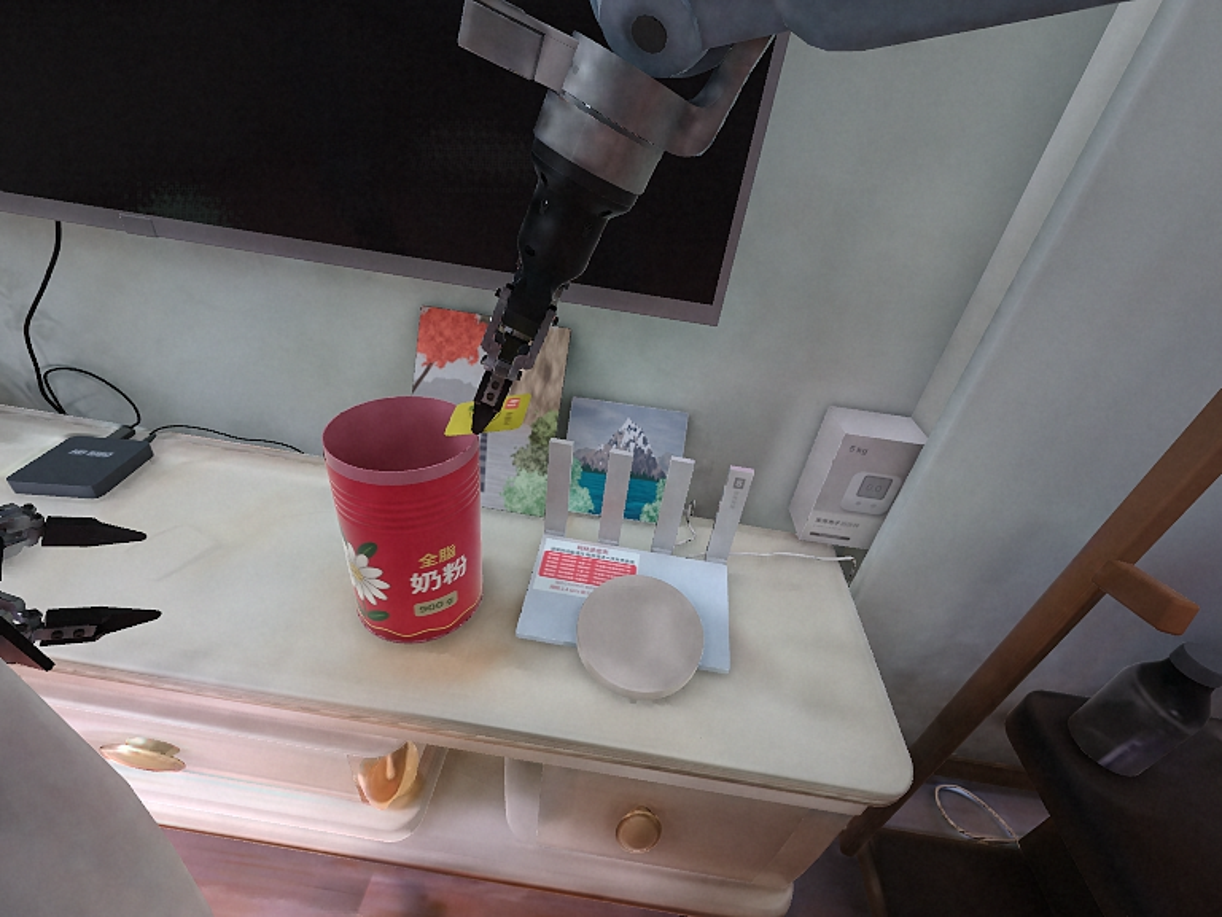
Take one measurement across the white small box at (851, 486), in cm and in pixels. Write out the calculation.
Physical size ~ 18.9 cm
Edge pixels: (829, 544), (881, 413)
Apparent size = sqrt((881 - 829)**2 + (544 - 413)**2) = 141 px
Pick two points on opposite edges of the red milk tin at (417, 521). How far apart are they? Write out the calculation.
Physical size ~ 24.3 cm
Edge pixels: (390, 396), (442, 636)
Apparent size = sqrt((442 - 390)**2 + (636 - 396)**2) = 246 px
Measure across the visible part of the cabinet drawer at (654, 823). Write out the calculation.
Physical size ~ 28.7 cm
Edge pixels: (539, 804), (782, 845)
Apparent size = sqrt((782 - 539)**2 + (845 - 804)**2) = 246 px
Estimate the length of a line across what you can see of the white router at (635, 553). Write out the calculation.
Physical size ~ 22.4 cm
Edge pixels: (541, 538), (726, 569)
Apparent size = sqrt((726 - 541)**2 + (569 - 538)**2) = 188 px
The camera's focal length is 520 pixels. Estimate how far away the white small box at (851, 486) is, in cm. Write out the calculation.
Distance = focal length * physical size / apparent size = 520 * 18.9 / 141 = 69.7 cm
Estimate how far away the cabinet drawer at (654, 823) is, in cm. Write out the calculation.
Distance = focal length * physical size / apparent size = 520 * 28.7 / 246 = 60.7 cm
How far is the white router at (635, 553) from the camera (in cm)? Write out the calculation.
Distance = focal length * physical size / apparent size = 520 * 22.4 / 188 = 62.0 cm
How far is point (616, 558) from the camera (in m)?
0.616
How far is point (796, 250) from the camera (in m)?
0.598
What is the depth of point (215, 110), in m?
0.488
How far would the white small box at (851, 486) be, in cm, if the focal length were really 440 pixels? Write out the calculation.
Distance = focal length * physical size / apparent size = 440 * 18.9 / 141 = 59.0 cm
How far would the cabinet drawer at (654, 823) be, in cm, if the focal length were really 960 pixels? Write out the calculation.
Distance = focal length * physical size / apparent size = 960 * 28.7 / 246 = 112.0 cm
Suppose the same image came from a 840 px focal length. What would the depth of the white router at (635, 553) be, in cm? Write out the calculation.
Distance = focal length * physical size / apparent size = 840 * 22.4 / 188 = 100.1 cm
